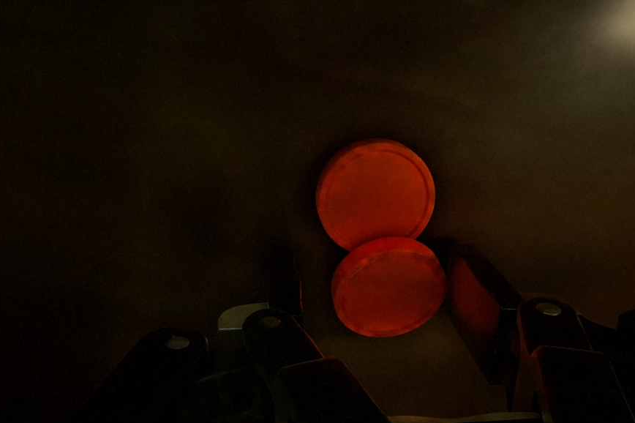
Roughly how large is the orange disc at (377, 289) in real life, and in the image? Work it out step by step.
Actual span: about 3.1 cm
Edge pixels: (334, 305), (442, 268)
Apparent span = sqrt((442 - 334)^2 + (305 - 268)^2) = 114 px
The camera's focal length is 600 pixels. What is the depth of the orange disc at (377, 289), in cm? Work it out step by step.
Depth = focal length * actual span / apparent span = 600 * 3.1 / 114 = 16.3 cm
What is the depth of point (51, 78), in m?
0.149
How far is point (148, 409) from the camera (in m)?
0.098
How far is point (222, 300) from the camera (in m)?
0.173
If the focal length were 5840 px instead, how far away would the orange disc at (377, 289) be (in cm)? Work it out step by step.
Depth = focal length * actual span / apparent span = 5840 * 3.1 / 114 = 158.8 cm
